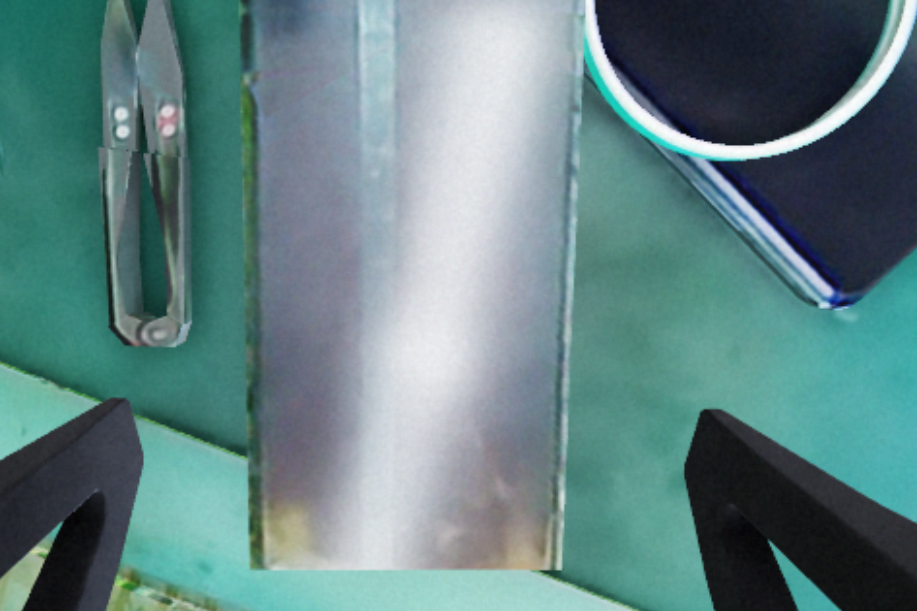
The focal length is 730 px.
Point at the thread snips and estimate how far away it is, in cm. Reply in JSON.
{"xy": [125, 84], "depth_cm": 20.0}
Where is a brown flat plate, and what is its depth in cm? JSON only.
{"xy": [417, 138], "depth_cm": 15.0}
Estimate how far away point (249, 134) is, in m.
0.151
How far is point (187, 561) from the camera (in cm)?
22.1
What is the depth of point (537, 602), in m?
0.220
